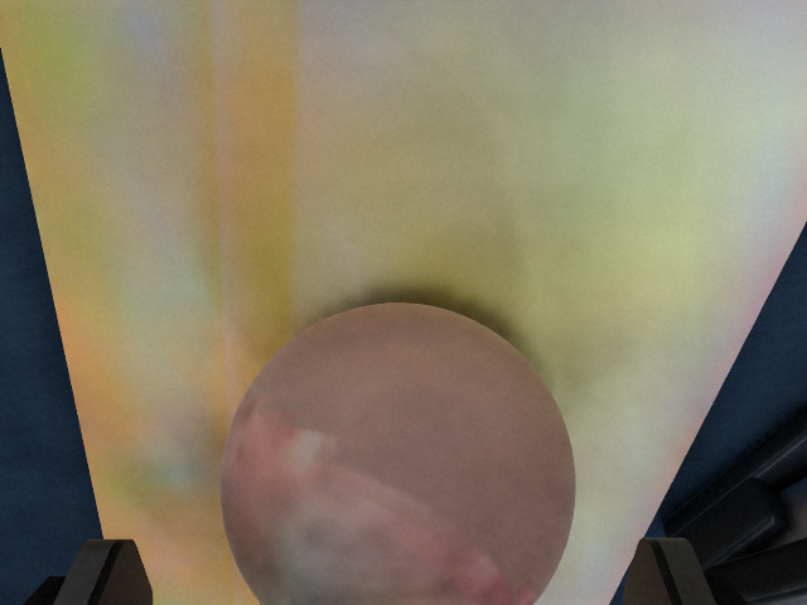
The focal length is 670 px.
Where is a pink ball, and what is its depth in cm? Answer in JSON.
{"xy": [363, 507], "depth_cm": 9.2}
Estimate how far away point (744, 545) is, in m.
0.164
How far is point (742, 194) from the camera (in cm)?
12.5
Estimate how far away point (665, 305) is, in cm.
13.9
